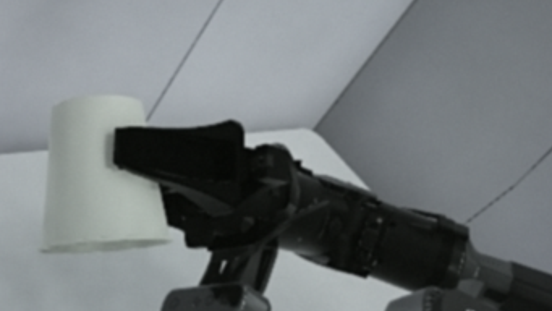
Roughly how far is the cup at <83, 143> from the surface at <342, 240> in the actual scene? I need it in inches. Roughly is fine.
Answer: The Euclidean distance from the cup at <83, 143> to the surface at <342, 240> measures 9 inches.
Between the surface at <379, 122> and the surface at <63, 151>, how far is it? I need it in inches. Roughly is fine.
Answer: The actual distance between the surface at <63, 151> and the surface at <379, 122> is close to 33 inches.
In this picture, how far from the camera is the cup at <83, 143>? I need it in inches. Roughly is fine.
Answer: The camera sees the cup at <83, 143> at a depth of 16 inches.
